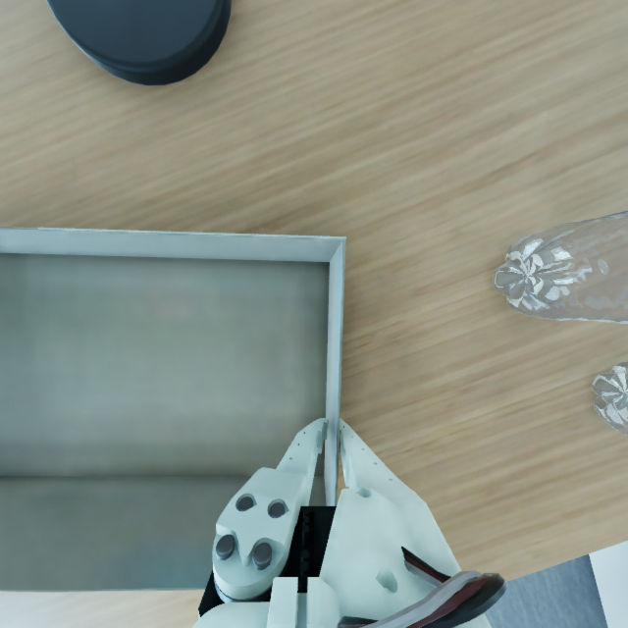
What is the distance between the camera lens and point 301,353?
0.546 ft

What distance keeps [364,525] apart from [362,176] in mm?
194

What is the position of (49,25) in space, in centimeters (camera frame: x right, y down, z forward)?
(-18.5, -20.2, 14.3)

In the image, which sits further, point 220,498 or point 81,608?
point 81,608

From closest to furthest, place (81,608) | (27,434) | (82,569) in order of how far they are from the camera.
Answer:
(82,569) → (27,434) → (81,608)

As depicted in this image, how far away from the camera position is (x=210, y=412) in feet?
0.558

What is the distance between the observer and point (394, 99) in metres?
0.152

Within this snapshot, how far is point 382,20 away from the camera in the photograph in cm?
14.7

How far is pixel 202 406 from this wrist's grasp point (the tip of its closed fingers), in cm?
9.4

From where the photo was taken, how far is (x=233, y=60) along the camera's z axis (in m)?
0.147

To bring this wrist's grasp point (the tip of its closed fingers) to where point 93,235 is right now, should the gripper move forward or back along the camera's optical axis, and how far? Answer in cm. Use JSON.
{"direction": "back", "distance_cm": 4.1}

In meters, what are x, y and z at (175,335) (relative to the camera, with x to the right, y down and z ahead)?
(-0.111, 0.017, 0.163)

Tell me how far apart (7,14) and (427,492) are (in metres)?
0.488

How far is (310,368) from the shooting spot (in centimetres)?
16.8

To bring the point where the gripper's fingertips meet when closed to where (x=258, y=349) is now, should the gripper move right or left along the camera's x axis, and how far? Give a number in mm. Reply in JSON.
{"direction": "left", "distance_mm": 41}

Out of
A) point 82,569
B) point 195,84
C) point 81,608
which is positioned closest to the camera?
point 82,569

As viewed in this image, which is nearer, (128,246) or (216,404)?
(128,246)

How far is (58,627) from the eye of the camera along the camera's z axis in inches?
7.57

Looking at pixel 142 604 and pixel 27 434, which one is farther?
pixel 142 604

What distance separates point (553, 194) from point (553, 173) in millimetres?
16

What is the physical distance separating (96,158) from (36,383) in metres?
0.183

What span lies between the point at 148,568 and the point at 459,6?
1.383 ft

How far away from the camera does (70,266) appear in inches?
6.17

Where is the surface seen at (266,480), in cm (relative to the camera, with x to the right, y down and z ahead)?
(-1.6, 5.7, 7.0)

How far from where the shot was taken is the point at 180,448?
0.173 meters

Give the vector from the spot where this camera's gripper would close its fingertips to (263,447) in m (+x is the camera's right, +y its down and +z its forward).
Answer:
(-0.039, 0.043, 0.035)

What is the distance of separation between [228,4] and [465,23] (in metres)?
0.168
